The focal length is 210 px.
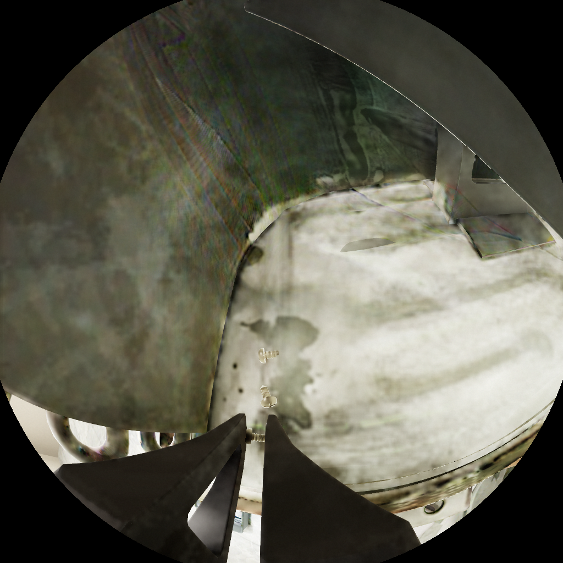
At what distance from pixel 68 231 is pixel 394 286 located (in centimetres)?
14.3

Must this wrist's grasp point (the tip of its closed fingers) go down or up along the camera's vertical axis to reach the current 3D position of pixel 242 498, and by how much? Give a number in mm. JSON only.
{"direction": "down", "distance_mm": 38}

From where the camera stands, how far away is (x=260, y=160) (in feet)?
0.44

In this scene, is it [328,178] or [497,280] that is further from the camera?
[328,178]

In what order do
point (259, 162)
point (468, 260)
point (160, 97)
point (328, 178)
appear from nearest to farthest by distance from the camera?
1. point (160, 97)
2. point (468, 260)
3. point (259, 162)
4. point (328, 178)

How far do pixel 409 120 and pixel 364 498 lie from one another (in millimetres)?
208

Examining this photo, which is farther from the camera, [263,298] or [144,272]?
[263,298]

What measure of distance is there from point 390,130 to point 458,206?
8.1cm

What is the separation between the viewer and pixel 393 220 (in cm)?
12.8

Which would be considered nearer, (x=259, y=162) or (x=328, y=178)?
(x=259, y=162)

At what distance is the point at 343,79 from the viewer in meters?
0.09

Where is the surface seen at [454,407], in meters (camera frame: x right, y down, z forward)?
(0.075, 0.054, 0.054)

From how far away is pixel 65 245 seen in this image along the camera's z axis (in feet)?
0.11

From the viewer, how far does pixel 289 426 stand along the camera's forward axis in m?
0.07

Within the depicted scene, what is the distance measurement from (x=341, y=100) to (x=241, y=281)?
0.512 ft

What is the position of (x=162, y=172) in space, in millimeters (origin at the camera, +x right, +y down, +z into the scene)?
(-56, -52, 76)

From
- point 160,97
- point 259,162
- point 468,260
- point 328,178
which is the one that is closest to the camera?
point 160,97

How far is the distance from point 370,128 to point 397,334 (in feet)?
0.50

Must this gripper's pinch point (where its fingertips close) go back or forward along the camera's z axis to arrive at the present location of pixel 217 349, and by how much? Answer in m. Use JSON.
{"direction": "forward", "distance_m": 0.033}

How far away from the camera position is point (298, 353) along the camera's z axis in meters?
0.09

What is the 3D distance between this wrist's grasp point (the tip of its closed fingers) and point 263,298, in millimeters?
73

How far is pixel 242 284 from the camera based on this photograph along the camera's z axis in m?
0.14

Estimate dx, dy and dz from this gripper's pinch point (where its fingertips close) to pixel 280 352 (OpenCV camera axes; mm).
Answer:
(10, -29, 21)

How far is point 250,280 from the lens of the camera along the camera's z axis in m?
0.14

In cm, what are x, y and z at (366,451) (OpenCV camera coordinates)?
(3.6, 7.1, 6.0)

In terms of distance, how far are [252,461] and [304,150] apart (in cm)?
20.5

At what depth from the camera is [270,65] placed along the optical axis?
83mm
